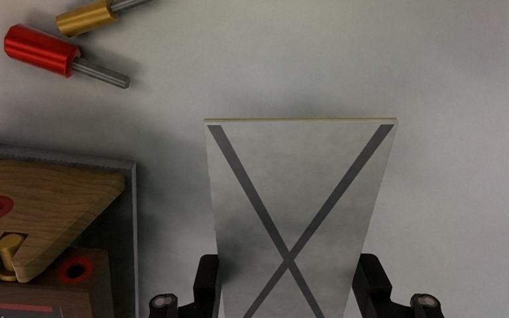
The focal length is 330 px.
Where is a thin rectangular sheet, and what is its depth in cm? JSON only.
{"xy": [303, 185], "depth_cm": 10.9}
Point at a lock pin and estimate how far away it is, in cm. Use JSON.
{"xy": [57, 59], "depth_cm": 15.5}
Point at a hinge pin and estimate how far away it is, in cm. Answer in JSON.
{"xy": [81, 24], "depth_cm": 15.2}
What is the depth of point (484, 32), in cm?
17.0
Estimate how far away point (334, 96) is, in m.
0.188
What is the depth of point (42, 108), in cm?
18.6
